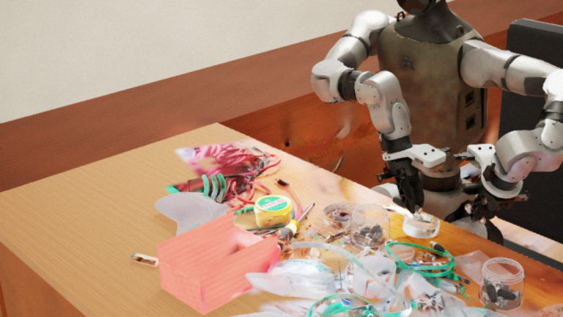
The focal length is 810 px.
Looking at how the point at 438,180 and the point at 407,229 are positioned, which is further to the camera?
the point at 438,180

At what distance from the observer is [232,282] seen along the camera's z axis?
1.33m

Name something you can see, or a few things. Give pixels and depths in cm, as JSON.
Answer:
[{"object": "blue handled pliers", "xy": [456, 288], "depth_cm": 133.3}, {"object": "red bin", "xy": [201, 281], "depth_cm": 127.7}]

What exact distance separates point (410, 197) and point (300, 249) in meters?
0.22

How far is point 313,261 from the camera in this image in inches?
55.85

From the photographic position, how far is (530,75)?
1.38m

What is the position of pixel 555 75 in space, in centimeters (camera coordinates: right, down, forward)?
(45.4, -13.8, 134.3)

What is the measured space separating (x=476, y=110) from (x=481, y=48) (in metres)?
0.17

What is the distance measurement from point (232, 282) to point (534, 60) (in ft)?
2.10

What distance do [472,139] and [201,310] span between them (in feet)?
2.19

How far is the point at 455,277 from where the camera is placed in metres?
1.37

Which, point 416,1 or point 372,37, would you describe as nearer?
point 416,1

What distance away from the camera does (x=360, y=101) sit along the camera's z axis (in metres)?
1.47

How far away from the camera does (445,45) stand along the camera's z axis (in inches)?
59.44

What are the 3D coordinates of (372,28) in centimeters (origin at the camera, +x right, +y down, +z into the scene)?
(18.2, -26.0, 162.8)

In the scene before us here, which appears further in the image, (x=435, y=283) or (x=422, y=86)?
(x=422, y=86)

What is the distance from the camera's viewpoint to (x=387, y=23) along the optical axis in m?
1.64

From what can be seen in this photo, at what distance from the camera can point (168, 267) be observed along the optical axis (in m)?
1.34
